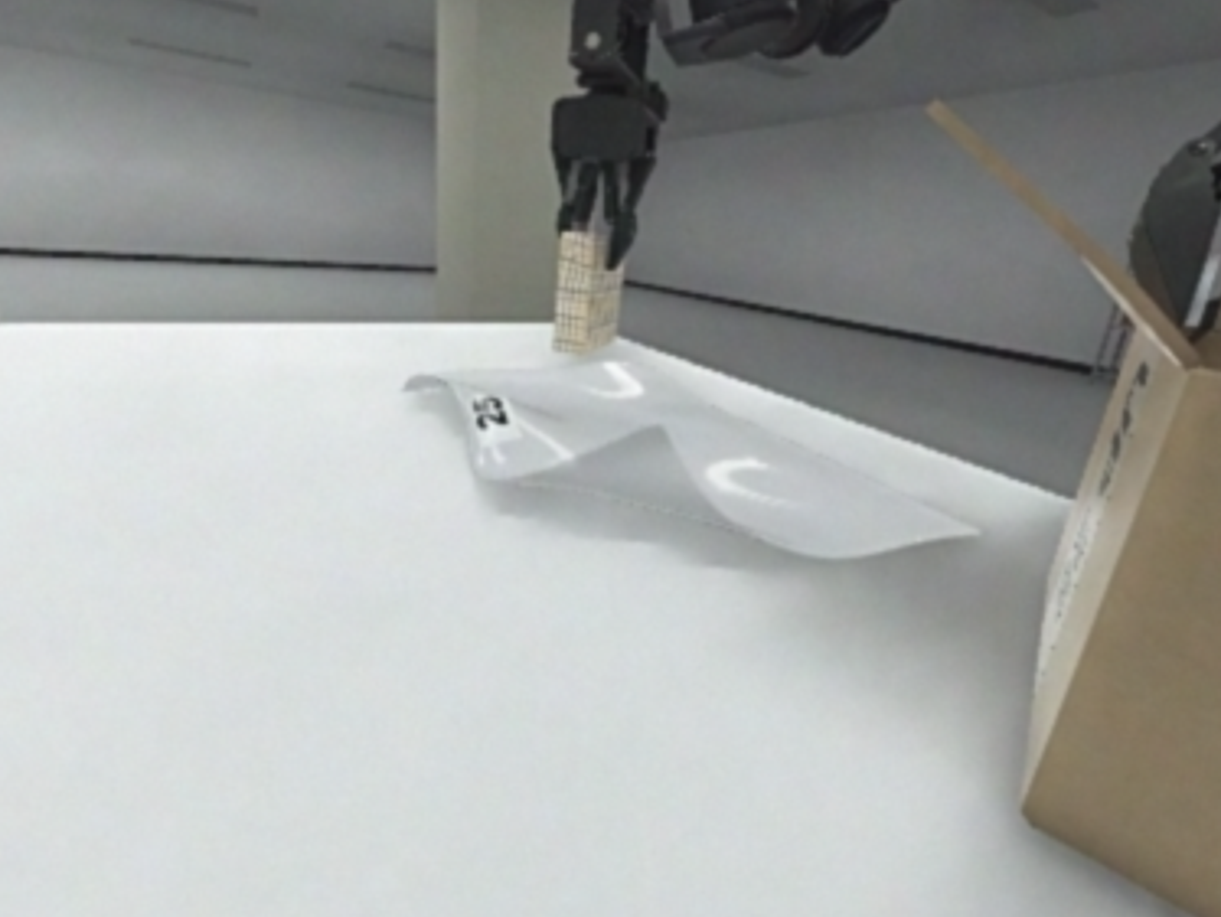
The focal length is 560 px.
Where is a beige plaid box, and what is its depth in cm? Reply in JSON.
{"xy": [586, 324], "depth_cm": 48.2}
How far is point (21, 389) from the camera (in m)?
0.335
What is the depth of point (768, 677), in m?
0.157
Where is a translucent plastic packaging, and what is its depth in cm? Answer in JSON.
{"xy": [781, 481], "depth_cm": 28.0}
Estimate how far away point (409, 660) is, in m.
0.153
